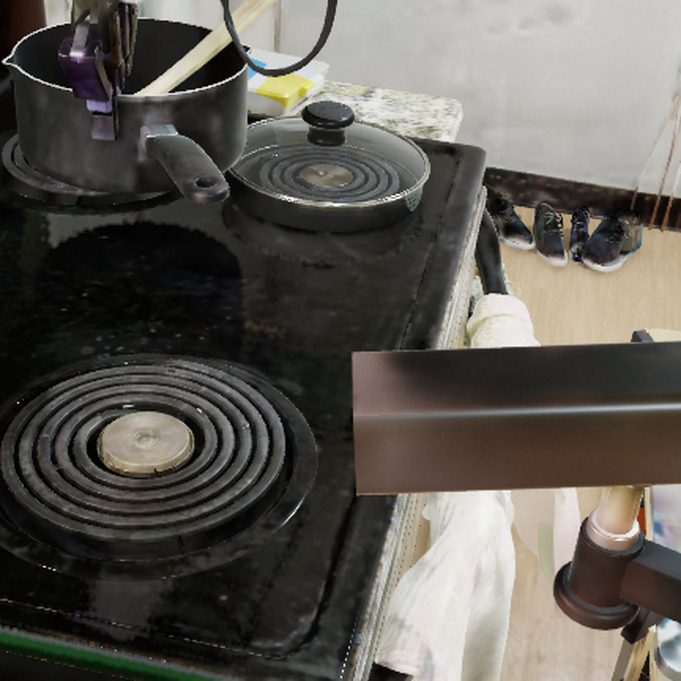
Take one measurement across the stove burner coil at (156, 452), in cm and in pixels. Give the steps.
Actual size: about 18.8 cm
Endpoints: (8, 427), (278, 473)
Size in the image = sqrt((278 - 8)^2 + (473 - 427)^2) = 274 px
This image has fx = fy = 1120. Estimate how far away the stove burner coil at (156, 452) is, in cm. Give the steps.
Depth = focal length * actual size / size in the image = 1120 * 18.8 / 274 = 76.8 cm
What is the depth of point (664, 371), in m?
0.30
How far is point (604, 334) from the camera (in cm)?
263.2
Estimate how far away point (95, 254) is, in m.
0.99
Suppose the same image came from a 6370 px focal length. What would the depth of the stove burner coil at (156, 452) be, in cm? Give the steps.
Depth = focal length * actual size / size in the image = 6370 * 18.8 / 274 = 437.1 cm
